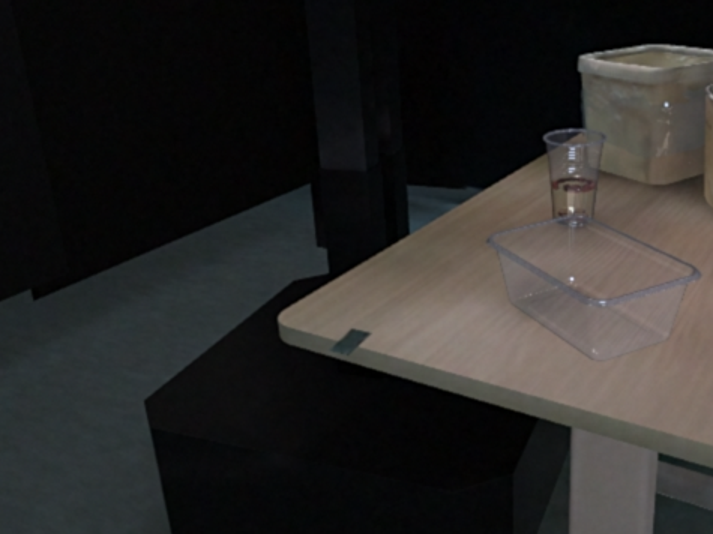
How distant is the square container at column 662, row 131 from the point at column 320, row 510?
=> Approx. 0.692 m
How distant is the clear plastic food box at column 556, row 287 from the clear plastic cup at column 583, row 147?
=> Approx. 0.277 m
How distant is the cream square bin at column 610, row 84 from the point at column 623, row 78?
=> Approx. 0.028 m
